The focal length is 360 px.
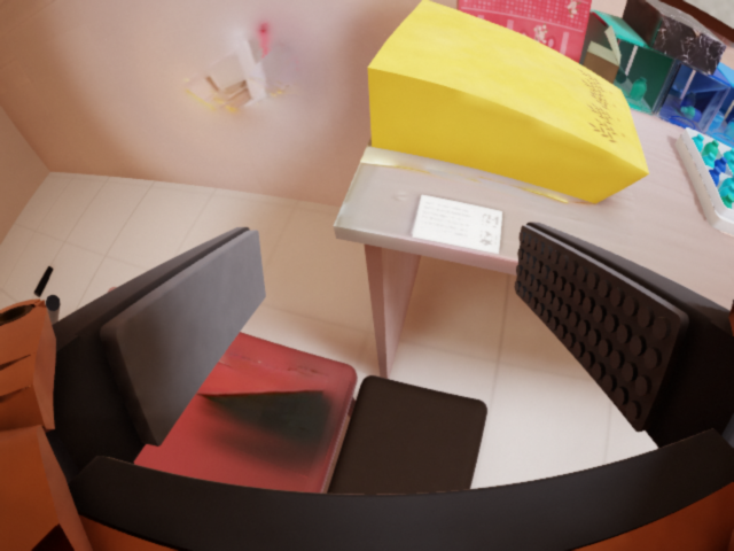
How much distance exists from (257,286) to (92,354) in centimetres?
6.0

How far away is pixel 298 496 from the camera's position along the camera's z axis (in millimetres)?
17

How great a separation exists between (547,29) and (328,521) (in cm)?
61.5

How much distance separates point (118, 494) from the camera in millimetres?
15

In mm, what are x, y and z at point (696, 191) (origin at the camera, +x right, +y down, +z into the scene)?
(455, -116, 340)

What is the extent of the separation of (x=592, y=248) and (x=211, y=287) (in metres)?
0.078

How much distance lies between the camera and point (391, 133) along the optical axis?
14.33 inches

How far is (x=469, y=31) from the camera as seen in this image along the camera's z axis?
34.9 centimetres

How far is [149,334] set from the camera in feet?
0.148

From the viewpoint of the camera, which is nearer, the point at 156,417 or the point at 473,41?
the point at 156,417

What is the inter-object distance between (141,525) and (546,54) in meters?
0.503

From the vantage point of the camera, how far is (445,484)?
0.467 meters

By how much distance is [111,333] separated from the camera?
0.122ft

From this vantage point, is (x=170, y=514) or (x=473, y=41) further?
(x=473, y=41)

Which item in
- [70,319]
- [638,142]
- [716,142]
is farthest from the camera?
[716,142]

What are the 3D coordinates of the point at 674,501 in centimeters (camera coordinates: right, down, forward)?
(1.8, 1.3, 1.2)

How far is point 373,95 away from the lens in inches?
12.99
